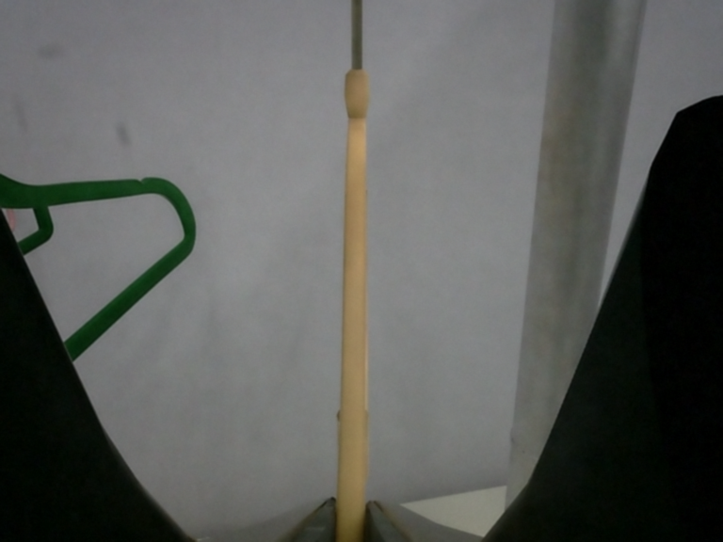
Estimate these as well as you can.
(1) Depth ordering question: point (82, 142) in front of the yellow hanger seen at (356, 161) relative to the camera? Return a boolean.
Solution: False
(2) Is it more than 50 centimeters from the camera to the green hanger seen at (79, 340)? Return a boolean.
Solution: False
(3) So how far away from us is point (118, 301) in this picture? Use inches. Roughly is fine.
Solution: 13 inches.
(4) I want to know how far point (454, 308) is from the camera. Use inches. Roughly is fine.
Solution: 22 inches.
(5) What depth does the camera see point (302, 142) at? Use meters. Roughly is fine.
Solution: 0.46 meters.
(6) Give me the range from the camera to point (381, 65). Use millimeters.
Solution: 448 millimeters.
